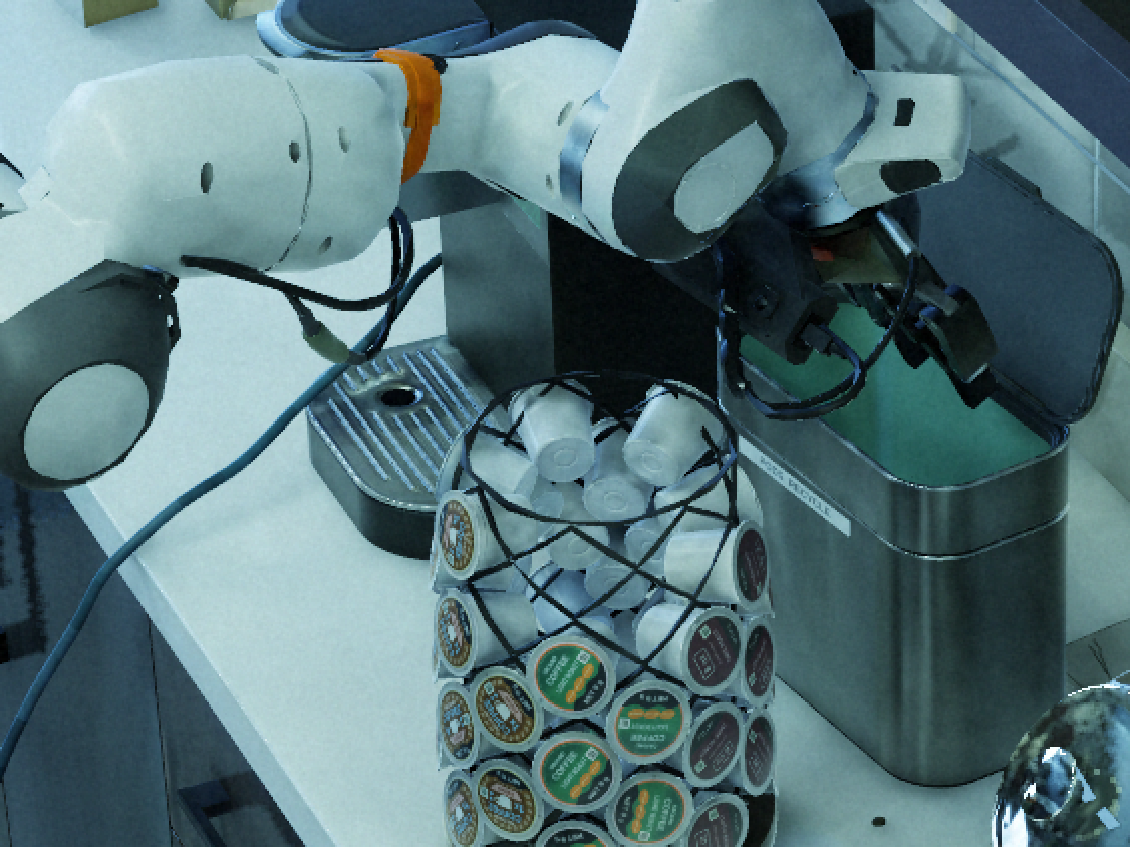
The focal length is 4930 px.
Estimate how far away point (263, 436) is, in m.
3.203
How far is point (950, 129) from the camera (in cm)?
269.9
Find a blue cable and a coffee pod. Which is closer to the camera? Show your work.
Blue cable: at (73, 631), depth: about 317.0 cm
Coffee pod: at (510, 791), depth: about 278.8 cm
Comparison: 278.8 < 317.0
Closer to the camera: coffee pod
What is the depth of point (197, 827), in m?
3.119
